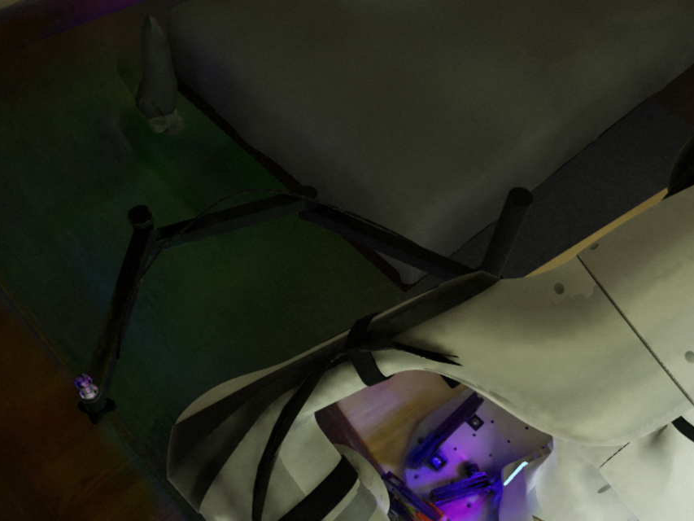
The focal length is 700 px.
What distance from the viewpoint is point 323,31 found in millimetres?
2121

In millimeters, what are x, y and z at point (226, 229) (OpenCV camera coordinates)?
(-163, -41, 959)

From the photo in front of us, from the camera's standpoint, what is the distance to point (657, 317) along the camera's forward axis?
1.192 feet

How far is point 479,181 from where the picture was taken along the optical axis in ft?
6.015

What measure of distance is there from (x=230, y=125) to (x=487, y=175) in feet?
2.833

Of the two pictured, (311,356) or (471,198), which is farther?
(471,198)

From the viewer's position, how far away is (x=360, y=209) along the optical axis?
1.892 metres

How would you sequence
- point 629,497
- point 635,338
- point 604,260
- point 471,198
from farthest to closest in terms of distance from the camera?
point 471,198 → point 629,497 → point 604,260 → point 635,338

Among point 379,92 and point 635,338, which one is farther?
point 379,92

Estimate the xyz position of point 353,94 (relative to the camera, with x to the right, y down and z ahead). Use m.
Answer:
(0.019, -0.467, 1.977)

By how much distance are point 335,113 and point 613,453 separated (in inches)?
55.65

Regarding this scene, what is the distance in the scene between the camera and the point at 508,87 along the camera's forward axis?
204.2cm

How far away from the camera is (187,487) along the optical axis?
0.459 metres

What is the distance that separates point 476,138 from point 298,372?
156.3 cm

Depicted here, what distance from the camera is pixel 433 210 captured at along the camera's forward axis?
69.42 inches

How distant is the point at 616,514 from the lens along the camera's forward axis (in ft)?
2.551

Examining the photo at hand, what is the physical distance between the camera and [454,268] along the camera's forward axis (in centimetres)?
95.4

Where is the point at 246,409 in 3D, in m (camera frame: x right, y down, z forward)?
(-0.064, 0.095, 0.451)

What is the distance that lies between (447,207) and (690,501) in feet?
3.981

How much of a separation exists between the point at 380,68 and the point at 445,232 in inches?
21.52

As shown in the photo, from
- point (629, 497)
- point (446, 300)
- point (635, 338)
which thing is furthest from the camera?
point (629, 497)

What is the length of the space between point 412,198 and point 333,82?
1.524 feet

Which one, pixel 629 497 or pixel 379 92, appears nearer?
pixel 629 497
